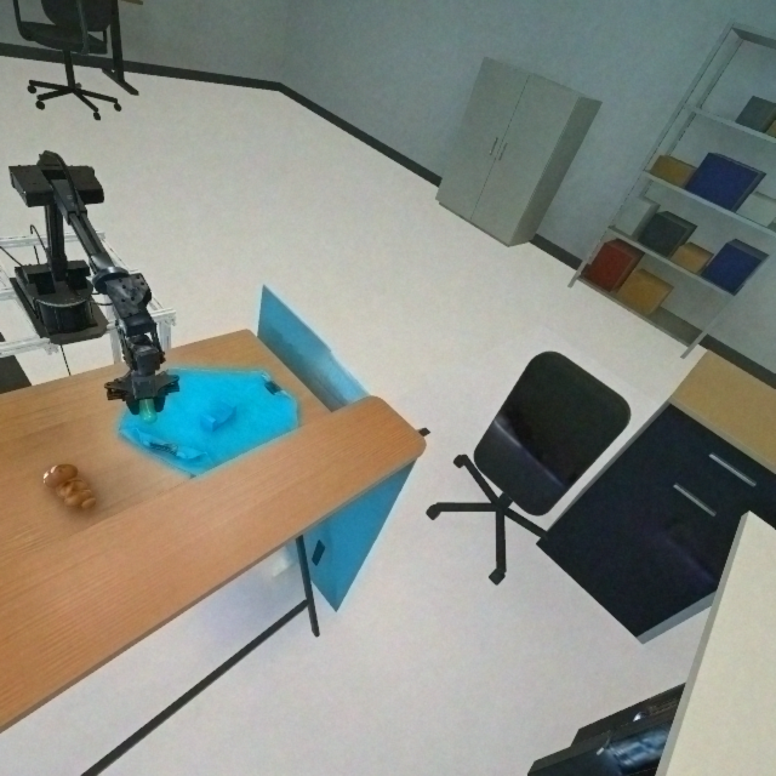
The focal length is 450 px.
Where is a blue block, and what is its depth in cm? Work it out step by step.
Position in the image: (222, 412)
Edges: (203, 425), (234, 403)
Span in the image = sqrt((234 - 203)^2 + (425 - 403)^2) = 38 px
Real span ≈ 6.6 cm
Distance from the camera = focal length * real span / span in the image = 450 * 6.6 / 38 = 78.2 cm
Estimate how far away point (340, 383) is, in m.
0.993
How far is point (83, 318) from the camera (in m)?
0.910
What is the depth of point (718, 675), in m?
0.744
